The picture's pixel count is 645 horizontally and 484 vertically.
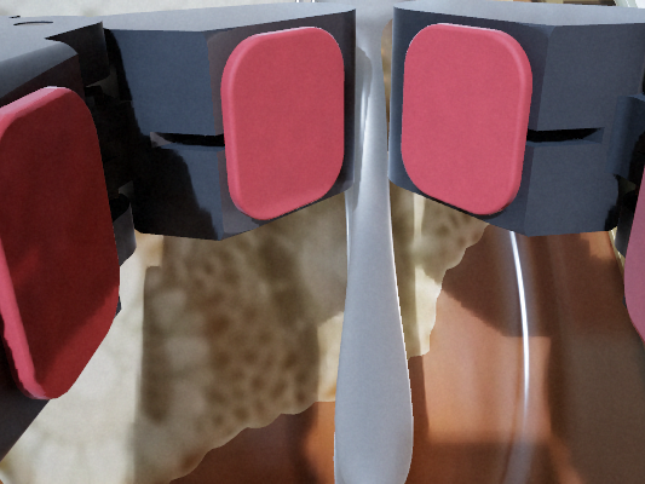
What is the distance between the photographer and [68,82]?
0.08 m

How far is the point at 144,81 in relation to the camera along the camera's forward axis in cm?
11.1

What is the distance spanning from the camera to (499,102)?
114mm

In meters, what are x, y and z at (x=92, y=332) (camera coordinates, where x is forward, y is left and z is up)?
(0.085, 0.030, -0.012)

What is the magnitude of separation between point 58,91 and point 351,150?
3.03 inches

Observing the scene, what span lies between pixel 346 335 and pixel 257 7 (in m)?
0.08

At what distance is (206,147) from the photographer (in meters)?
0.12

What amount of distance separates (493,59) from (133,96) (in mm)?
63

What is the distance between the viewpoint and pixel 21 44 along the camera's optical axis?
84mm

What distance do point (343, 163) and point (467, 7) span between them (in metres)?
0.04

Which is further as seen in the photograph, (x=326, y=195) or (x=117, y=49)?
(x=326, y=195)

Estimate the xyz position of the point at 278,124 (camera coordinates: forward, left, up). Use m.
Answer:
(0.119, 0.008, 0.022)

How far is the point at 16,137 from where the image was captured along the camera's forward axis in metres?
0.07

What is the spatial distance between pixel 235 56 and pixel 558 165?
0.196 feet

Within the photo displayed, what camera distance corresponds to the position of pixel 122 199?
12.2cm

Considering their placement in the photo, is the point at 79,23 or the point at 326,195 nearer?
the point at 79,23

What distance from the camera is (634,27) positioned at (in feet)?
0.35

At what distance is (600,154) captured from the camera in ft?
0.38

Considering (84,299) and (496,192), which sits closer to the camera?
(84,299)

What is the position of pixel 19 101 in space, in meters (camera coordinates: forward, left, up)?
(0.070, 0.033, 0.015)

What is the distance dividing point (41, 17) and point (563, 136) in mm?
95

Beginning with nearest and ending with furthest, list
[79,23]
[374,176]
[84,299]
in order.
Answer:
[84,299] < [79,23] < [374,176]

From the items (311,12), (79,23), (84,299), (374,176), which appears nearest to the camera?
(84,299)
